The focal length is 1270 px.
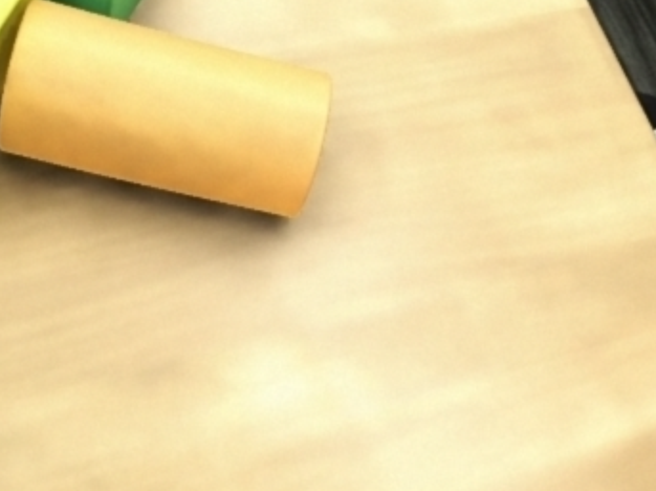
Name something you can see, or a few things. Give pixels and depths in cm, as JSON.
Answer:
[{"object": "orange cylinder block", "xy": [121, 71], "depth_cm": 29.7}]

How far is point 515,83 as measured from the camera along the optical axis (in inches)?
14.84

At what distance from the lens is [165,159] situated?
0.304 metres

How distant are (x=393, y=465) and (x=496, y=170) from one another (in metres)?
0.094

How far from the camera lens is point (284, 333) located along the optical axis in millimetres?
322

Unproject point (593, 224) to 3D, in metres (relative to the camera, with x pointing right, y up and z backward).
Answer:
(0.076, 0.006, -0.362)

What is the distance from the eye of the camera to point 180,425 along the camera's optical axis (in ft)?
1.001

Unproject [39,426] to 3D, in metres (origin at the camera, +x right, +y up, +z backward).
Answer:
(-0.066, -0.041, -0.296)

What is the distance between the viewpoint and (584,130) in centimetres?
37.6

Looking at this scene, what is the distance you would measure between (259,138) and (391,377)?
7.1 cm

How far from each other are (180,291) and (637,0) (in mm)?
1562

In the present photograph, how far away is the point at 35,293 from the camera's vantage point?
1.015ft

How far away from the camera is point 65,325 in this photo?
308 millimetres

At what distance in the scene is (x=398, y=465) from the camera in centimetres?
31.5
